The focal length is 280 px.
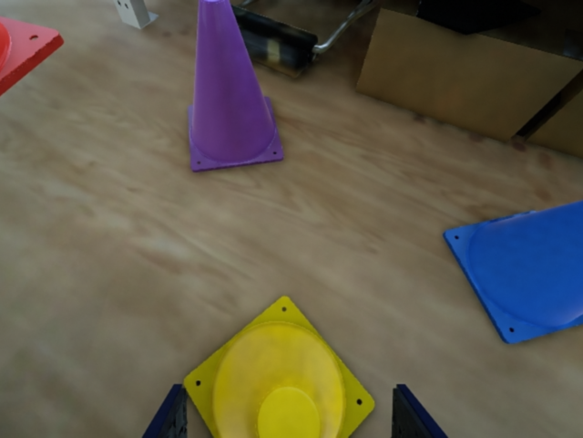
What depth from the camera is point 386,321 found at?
0.993ft

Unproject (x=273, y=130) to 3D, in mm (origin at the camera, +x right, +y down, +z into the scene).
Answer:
(-28, -127, 408)

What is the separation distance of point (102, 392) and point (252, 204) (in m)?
0.24

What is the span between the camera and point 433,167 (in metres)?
0.41

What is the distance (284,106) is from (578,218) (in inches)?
14.19

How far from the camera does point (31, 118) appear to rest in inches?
15.78

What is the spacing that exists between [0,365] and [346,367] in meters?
0.33

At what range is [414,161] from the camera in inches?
16.07

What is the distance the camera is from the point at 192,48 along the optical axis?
502 millimetres

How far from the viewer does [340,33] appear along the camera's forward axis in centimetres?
48.9

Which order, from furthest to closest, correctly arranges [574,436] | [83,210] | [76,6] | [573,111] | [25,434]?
[76,6]
[573,111]
[83,210]
[574,436]
[25,434]

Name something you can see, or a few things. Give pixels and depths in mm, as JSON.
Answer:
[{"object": "striped padded cylinder", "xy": [302, 48], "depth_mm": 467}, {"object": "yellow cone", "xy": [260, 373], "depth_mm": 141}, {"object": "purple cone", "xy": [221, 135], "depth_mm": 350}, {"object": "blue cone", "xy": [545, 289], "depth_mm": 277}]

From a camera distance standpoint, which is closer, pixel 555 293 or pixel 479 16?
pixel 555 293

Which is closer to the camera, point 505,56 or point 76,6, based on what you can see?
point 505,56

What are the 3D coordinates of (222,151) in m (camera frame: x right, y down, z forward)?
(-0.092, -0.088, 0.367)

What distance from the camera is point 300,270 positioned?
12.65 inches

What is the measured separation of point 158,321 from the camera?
0.929ft

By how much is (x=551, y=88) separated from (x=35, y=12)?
880 millimetres
